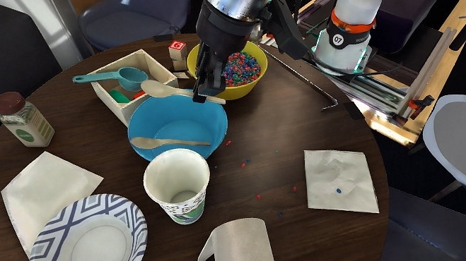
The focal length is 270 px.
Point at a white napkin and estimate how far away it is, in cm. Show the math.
Location: (350, 174)
Edge pixels: (306, 181), (372, 181)
Apparent size = 372 - 306 = 66 px
True size ~ 12.3 cm
Depth = focal length * true size / apparent size = 270 * 12.3 / 66 = 50.3 cm
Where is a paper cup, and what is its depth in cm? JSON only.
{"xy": [177, 187], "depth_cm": 46.4}
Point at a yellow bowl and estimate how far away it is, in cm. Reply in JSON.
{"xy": [228, 92], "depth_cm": 56.6}
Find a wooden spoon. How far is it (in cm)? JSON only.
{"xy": [166, 91], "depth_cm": 46.4}
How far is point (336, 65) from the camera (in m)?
0.841
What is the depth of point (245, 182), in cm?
50.0
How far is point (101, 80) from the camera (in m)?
0.552
